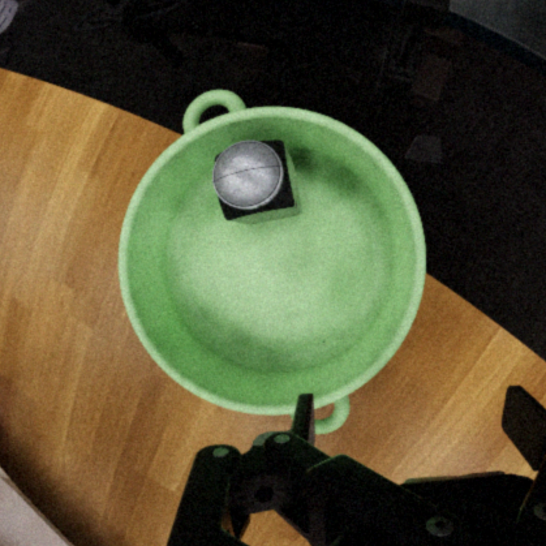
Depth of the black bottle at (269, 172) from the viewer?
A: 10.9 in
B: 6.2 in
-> B
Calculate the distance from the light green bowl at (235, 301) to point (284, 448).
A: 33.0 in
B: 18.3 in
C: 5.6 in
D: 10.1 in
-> C
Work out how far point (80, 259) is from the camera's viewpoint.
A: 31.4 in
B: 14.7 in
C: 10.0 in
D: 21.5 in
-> C
